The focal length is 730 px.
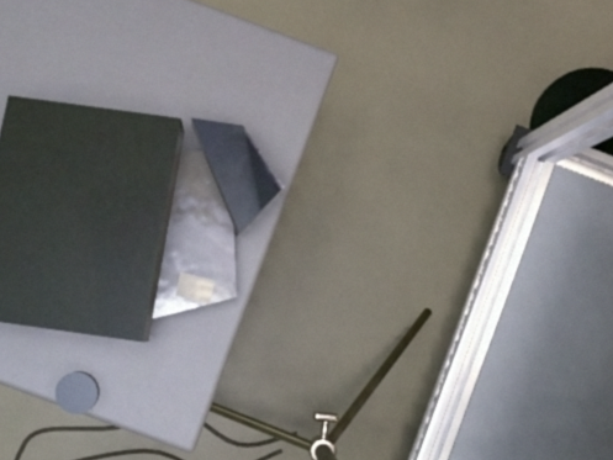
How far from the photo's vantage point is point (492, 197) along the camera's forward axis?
1215mm

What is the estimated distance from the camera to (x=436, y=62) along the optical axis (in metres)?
1.232

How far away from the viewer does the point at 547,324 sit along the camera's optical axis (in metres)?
1.042

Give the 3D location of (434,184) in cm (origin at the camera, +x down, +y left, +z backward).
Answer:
(-6.9, -19.9, -120.5)

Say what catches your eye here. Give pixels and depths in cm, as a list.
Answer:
- dark angular block (242,183): 76.0 cm
- dark box (65,188): 71.8 cm
- flat bag (210,247): 77.6 cm

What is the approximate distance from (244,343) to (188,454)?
193mm

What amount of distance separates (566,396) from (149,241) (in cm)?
63.7

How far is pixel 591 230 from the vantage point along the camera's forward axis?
3.507 feet

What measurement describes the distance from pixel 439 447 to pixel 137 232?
543 millimetres

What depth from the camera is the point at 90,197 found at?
719mm

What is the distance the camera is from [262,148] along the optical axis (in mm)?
805

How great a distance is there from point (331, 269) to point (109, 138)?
1.697ft

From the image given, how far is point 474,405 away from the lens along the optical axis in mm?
1013

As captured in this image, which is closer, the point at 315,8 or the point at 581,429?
the point at 581,429

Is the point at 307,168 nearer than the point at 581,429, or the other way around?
the point at 581,429

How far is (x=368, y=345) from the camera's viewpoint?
45.49 inches

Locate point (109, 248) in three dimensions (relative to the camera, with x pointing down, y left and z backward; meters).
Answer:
(0.018, 0.196, -0.713)
